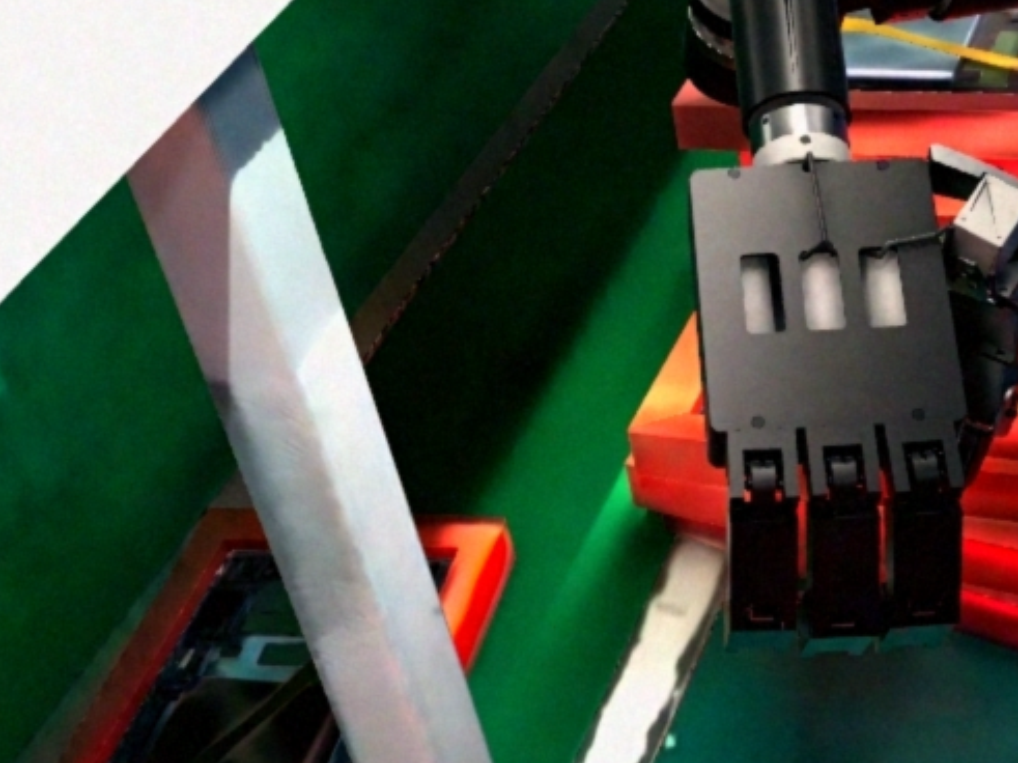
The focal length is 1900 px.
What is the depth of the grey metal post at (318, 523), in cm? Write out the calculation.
Actual size ≈ 6.1 cm
Edge pixels: (267, 543), (404, 491)
Apparent size = √((404 - 267)² + (543 - 491)²) = 147 px
Distance = focal length × actual size / apparent size = 1900 × 6.1 / 147 = 78.8 cm
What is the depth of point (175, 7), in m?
0.615
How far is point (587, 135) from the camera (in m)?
1.740
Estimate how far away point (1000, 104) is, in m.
1.191
